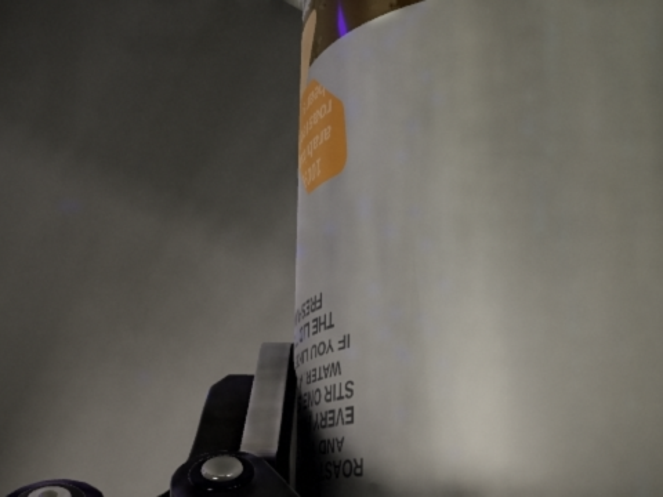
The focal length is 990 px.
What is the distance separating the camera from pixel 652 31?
0.13 metres

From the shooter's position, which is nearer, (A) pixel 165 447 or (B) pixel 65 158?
(B) pixel 65 158

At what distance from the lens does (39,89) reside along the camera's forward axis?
1.321 feet

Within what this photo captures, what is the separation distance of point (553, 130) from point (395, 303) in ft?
0.10

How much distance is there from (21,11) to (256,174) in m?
0.11

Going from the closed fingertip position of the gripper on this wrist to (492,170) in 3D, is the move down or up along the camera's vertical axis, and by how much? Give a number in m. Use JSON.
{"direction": "up", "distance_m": 0.032}

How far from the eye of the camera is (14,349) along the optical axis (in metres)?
0.43

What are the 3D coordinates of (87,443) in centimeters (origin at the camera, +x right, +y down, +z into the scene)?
(-11.0, 8.8, 45.1)

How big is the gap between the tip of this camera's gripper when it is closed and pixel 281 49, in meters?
0.28

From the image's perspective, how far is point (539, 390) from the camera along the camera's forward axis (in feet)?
0.37

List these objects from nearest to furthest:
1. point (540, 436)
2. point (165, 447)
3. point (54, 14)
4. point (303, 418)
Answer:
point (540, 436) < point (303, 418) < point (54, 14) < point (165, 447)

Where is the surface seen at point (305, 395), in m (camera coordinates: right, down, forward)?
(-0.004, 0.020, 0.137)

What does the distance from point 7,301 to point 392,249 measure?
33.2 centimetres

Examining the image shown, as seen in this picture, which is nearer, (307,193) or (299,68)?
(307,193)

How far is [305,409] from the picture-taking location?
0.14 meters

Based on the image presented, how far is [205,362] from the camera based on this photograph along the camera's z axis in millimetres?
452

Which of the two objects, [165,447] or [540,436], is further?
[165,447]

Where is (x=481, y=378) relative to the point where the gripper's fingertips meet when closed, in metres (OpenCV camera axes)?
(-0.013, -0.007, -0.051)

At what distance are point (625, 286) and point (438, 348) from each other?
2.4cm

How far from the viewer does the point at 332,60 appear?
14.5cm

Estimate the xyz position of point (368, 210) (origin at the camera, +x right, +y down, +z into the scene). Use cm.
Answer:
(0.5, -0.5, 13.1)

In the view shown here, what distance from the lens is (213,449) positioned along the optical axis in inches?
5.13

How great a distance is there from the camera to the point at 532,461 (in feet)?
0.37

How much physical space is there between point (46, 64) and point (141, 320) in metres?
0.12

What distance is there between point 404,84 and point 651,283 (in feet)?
0.14

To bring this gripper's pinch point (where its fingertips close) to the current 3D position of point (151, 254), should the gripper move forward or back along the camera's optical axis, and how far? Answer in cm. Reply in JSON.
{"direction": "forward", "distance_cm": 26.5}

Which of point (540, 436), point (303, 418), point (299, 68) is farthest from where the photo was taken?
point (299, 68)
